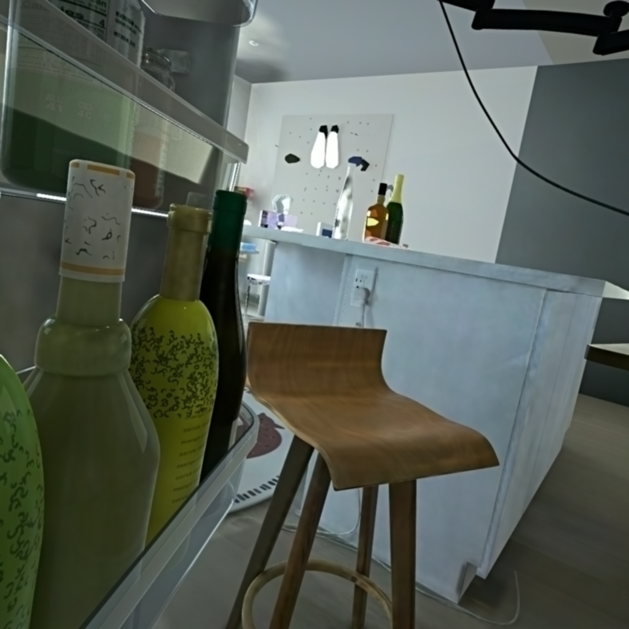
### Range to the spot at (529,371) (cm)? Number only.
118.3

### Distance of the spot at (529,371) relative to the wooden chair at (340,393) (cm)? Number only.
50.0

### Which is nearer to us in this shot, the wooden chair at (340,393) or the spot at (361,449)?
spot at (361,449)

### The spot at (417,359) closer than 60cm to the lens?
no

### camera distance: the spot at (607,30) less than the spot at (382,492)?
yes

### Any idea how far the spot at (417,359) is from the spot at (377,357) (cm)? Number only.
25.9

### What depth does the camera see the spot at (527,316) at (cm)? Number only.
117.9

